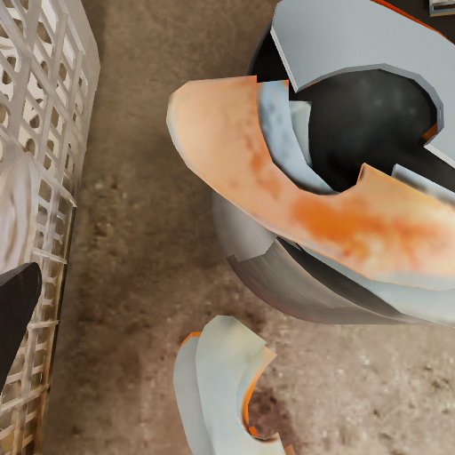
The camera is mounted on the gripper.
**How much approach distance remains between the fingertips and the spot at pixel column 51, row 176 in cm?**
It's 22.7 cm.

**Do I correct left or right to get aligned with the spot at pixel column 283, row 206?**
Pretty sure it's right.

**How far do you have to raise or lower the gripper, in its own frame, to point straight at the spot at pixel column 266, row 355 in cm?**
Roughly 17.6 cm down.

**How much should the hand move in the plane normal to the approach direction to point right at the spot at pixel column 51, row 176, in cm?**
Move the gripper 11.9 cm left and 4.5 cm down.

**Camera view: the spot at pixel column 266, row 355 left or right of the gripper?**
Hmm, right.

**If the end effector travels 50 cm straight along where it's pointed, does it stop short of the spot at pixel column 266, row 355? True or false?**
false

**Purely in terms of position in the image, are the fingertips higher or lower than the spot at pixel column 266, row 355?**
The fingertips are higher in the image.

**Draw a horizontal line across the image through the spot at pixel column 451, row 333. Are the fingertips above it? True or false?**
True.

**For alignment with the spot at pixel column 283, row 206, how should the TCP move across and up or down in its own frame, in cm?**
To center the spot at pixel column 283, row 206 on the tool axis, the gripper moves 2.3 cm right and 2.4 cm down.

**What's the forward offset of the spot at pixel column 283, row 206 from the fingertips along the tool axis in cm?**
Estimated 9.5 cm.

